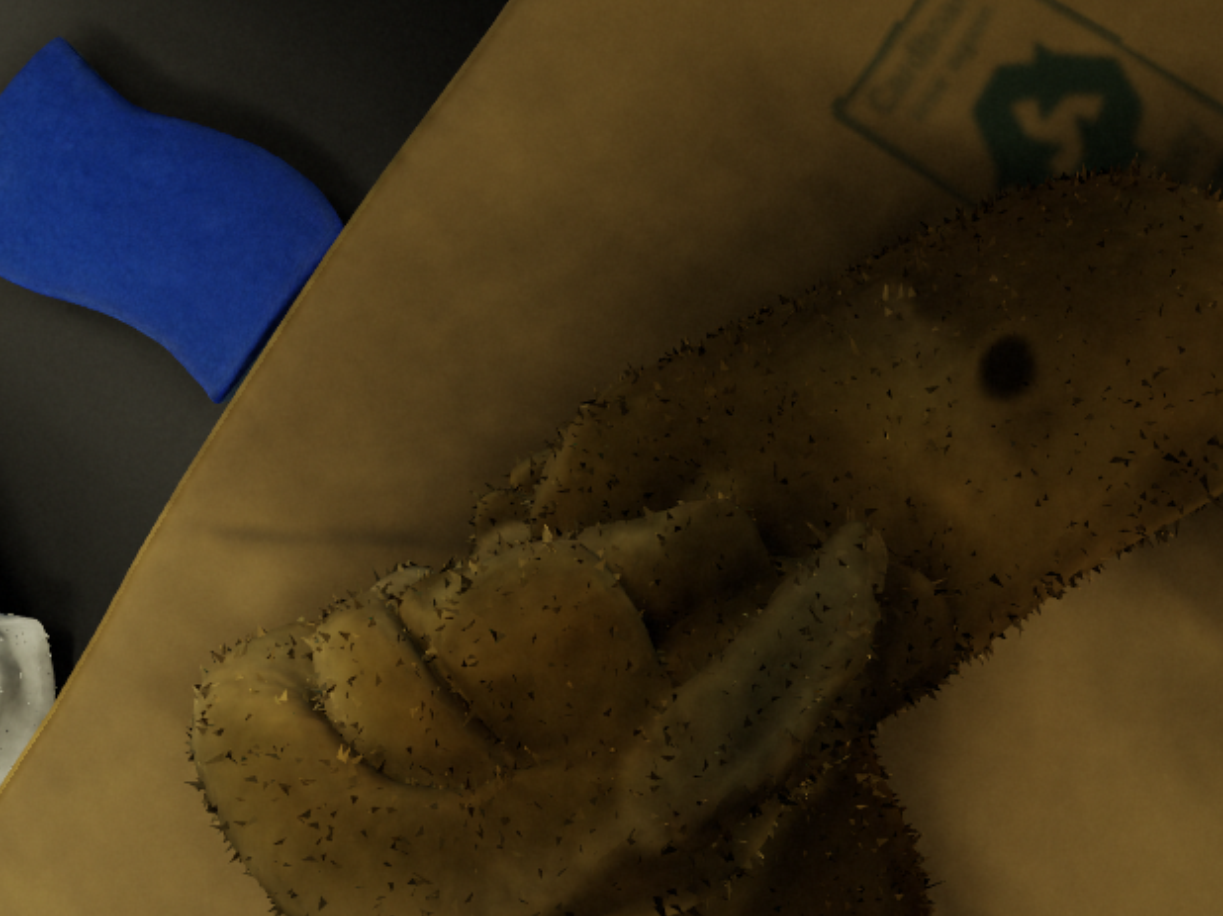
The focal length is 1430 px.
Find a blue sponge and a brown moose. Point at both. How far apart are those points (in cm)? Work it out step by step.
Blue sponge: at (90, 206), depth ≈ 42.6 cm
Brown moose: at (382, 780), depth ≈ 12.9 cm
Difference in the image plane ≈ 15.6 cm
Depth difference = 42.6 - 12.9 = 29.7 cm
Distance = sqrt(difference in the image plane^2 + depth difference^2) = sqrt(15.6^2 + 29.7^2) = 33.5 cm
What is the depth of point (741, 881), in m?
0.132
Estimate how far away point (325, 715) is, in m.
0.139
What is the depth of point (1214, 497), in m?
0.146
